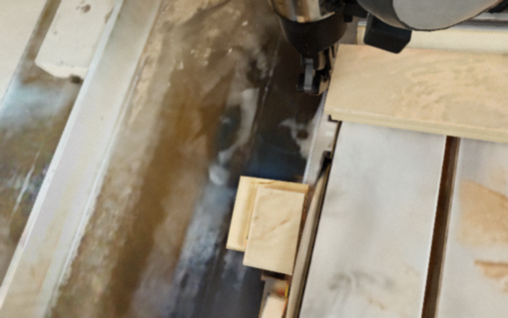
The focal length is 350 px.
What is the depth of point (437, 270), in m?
0.418
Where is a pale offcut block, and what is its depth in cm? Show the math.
Position in the image: (282, 217)
Edge pixels: (268, 270), (283, 190)
Size in pixels = sqrt((283 - 268)**2 + (270 - 190)**2) = 81 px
Physical size ~ 10.0 cm
Depth = focal length * physical size / size in pixels = 350 * 10.0 / 81 = 43.2 cm
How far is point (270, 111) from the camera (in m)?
0.521
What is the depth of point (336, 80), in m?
0.467
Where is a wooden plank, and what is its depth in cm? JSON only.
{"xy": [500, 140], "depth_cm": 41.5}
